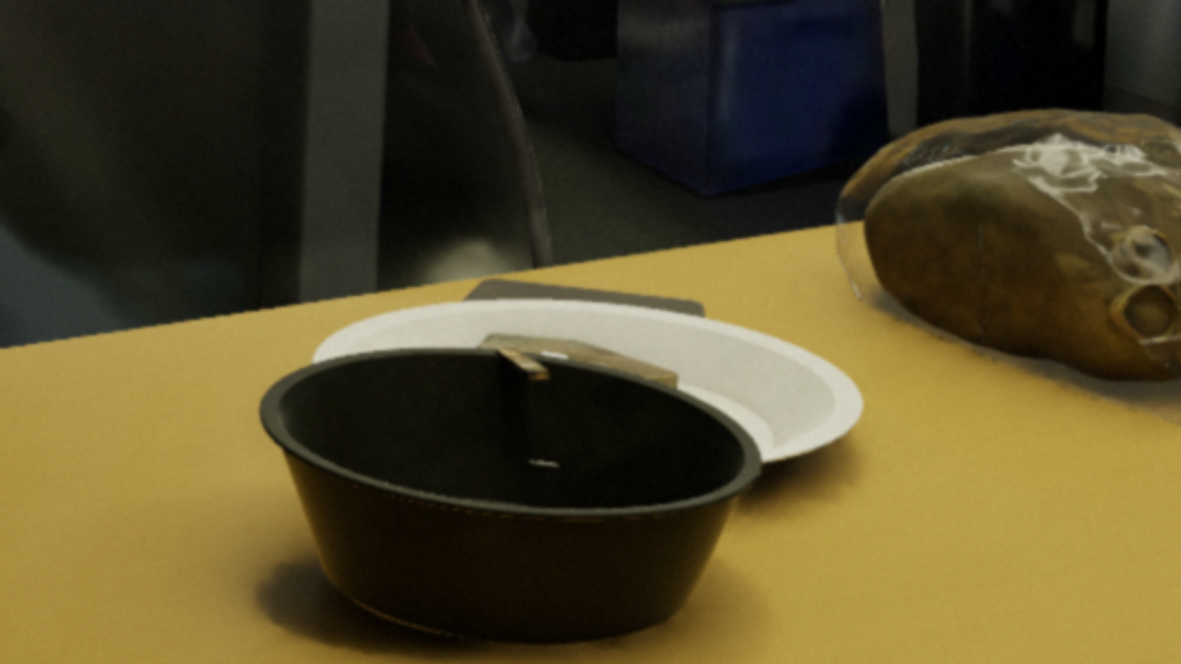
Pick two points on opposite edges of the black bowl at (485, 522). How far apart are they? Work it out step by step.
Real size ≈ 15.5 cm
Opposite edges: (287, 464), (724, 526)
Size in pixels = √((724 - 287)² + (526 - 464)²) = 441 px
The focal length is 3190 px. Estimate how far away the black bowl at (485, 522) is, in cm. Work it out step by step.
Distance = focal length · real size / size in pixels = 3190 · 15.5 / 441 = 112.1 cm
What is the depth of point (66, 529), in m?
1.19
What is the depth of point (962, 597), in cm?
119.5
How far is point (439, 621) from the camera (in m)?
1.11
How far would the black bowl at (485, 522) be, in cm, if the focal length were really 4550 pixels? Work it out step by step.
Distance = focal length · real size / size in pixels = 4550 · 15.5 / 441 = 159.9 cm
